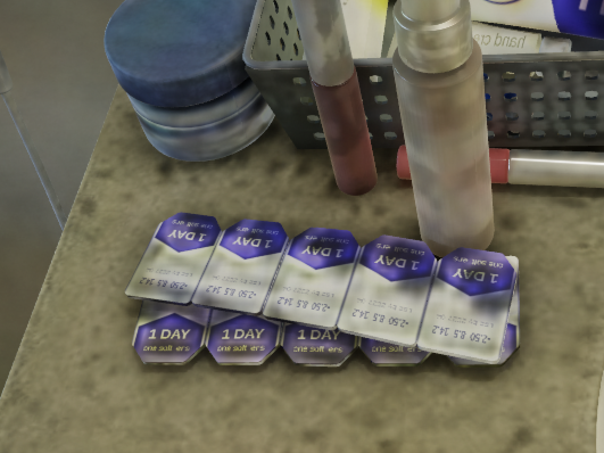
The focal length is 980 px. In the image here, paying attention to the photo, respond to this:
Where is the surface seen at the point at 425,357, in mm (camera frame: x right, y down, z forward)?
(44, 47, 347)

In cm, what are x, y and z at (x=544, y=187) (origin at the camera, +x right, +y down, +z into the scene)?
(9.7, -1.6, 38.9)

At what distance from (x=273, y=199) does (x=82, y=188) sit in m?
0.089

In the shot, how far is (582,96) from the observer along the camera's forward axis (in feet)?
1.211

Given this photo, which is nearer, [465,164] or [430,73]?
[430,73]

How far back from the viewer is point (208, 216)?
399 mm

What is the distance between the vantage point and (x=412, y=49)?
29.7cm

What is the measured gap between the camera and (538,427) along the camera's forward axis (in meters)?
0.328

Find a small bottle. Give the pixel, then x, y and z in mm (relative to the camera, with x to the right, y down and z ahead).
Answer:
[431,145], at (43, -27, 324)

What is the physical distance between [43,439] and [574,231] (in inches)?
8.43

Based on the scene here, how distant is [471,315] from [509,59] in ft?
0.310

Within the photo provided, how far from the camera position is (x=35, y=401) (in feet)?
1.225

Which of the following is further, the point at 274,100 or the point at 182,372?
the point at 274,100

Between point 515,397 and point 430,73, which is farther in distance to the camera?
point 515,397

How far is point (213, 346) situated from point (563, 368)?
12.7cm

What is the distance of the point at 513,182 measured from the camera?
15.23 inches

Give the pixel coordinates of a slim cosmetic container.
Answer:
[356,149]

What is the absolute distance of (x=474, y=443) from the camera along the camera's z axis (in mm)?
329

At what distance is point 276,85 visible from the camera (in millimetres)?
388
